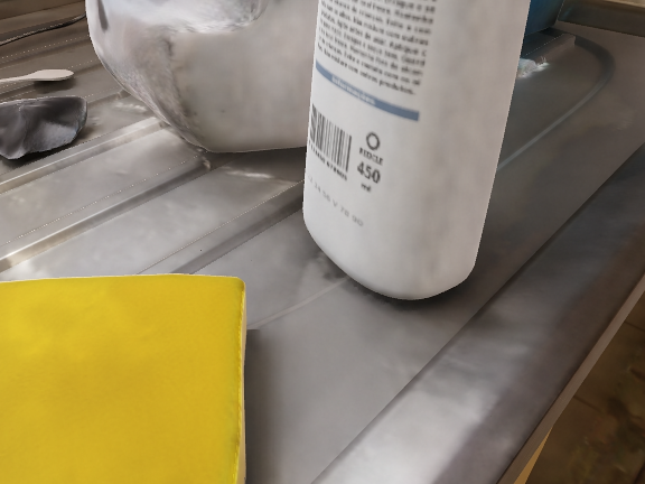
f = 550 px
<question>Distance of the spot at pixel column 527, row 316 from the lens?</question>
<answer>Approximately 17.4 cm.</answer>
<question>How far off is the white cleaner bottle at pixel column 429, row 98 from whoever took this picture?</question>
<answer>Its depth is about 14.1 cm.</answer>
<question>For this image, is the spot at pixel column 611, row 127 less than 20 cm away from the camera? (Y/N)</question>
<answer>N.</answer>
<question>For the spot at pixel column 43, row 182 and the spot at pixel column 318, row 468, which is farther from the camera?</question>
<answer>The spot at pixel column 43, row 182 is the more distant one.</answer>
<question>Which sits further from the lens, the spot at pixel column 121, row 271 or the spot at pixel column 215, row 322?</question>
<answer>Looks like the spot at pixel column 121, row 271.</answer>
<question>Distance from camera to the spot at pixel column 474, row 296: does it exceed 30 cm? (Y/N)</question>
<answer>N.</answer>
